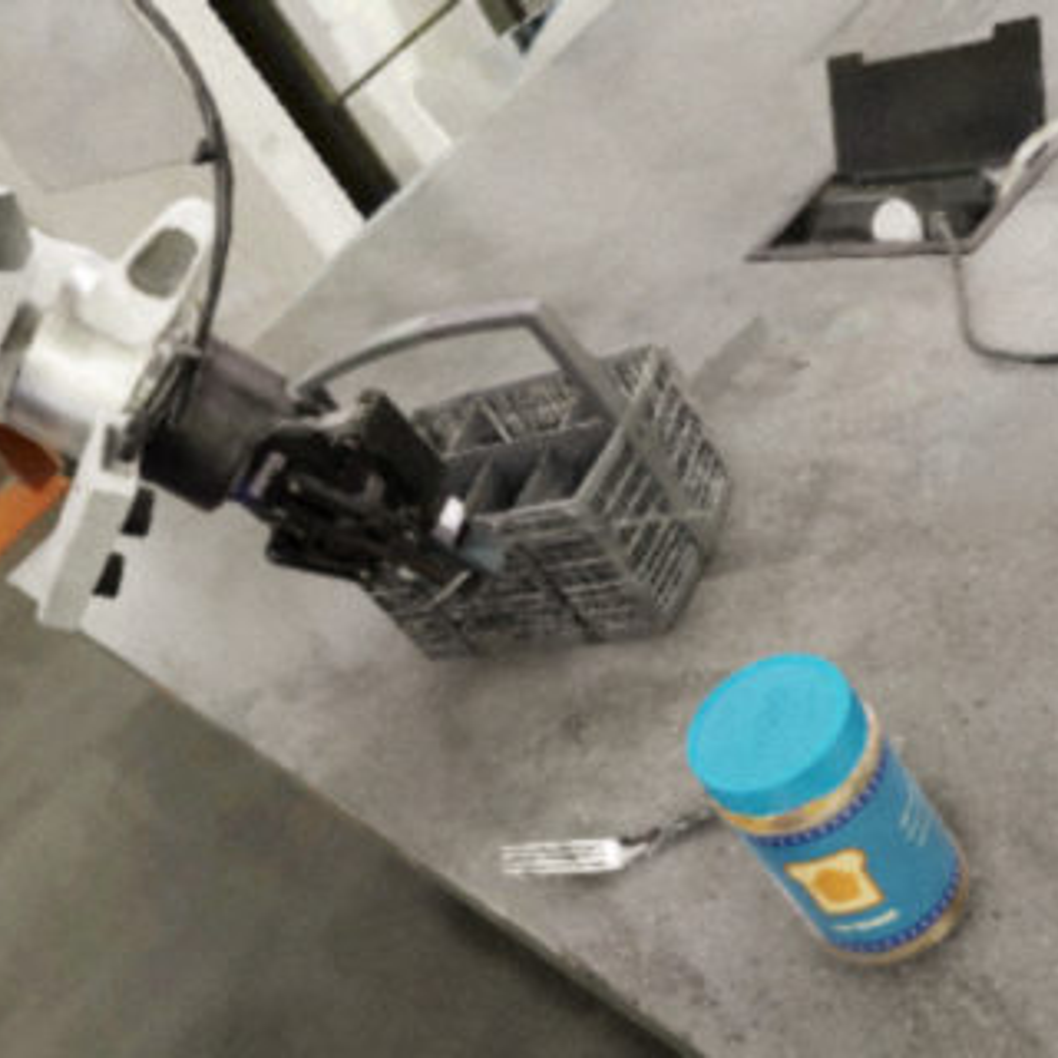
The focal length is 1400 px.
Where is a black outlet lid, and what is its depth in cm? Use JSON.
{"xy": [973, 100], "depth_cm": 105.9}
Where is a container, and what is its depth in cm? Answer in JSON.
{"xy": [768, 768], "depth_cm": 55.0}
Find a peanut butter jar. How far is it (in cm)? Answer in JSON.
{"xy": [907, 877], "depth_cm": 57.3}
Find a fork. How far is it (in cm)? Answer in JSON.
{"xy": [649, 841], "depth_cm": 73.3}
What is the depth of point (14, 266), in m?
0.53
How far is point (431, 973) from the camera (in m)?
2.20
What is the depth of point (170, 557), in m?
1.42
